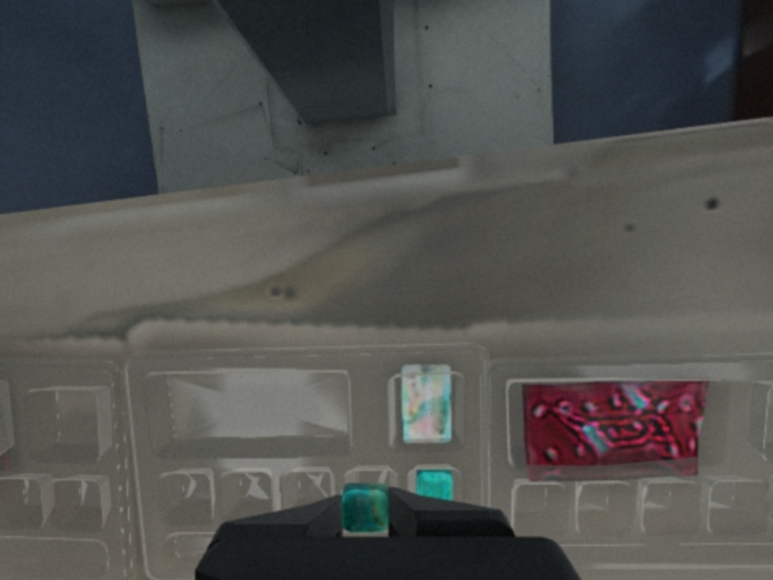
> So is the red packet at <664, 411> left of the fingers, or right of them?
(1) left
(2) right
(2) right
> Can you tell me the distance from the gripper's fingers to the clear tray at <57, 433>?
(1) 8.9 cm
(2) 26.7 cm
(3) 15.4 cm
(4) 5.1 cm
(3) 15.4 cm
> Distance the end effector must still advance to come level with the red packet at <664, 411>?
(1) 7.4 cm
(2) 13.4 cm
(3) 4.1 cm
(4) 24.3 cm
(3) 4.1 cm
